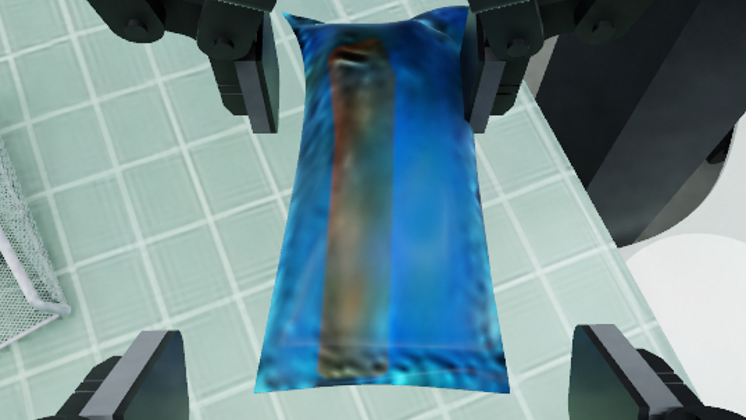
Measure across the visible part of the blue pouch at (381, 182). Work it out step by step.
Real span ≈ 9.8 cm
Edge pixels: (381, 23), (381, 384)
Span in the image = 384 - 23 = 361 px
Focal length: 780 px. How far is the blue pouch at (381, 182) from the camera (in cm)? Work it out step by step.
Distance from the camera = focal length * real span / span in the image = 780 * 9.8 / 361 = 21.2 cm
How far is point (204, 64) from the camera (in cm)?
46.2
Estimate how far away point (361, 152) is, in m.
0.198
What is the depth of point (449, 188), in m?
0.198
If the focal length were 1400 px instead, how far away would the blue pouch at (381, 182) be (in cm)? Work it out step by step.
Distance from the camera = focal length * real span / span in the image = 1400 * 9.8 / 361 = 38.0 cm
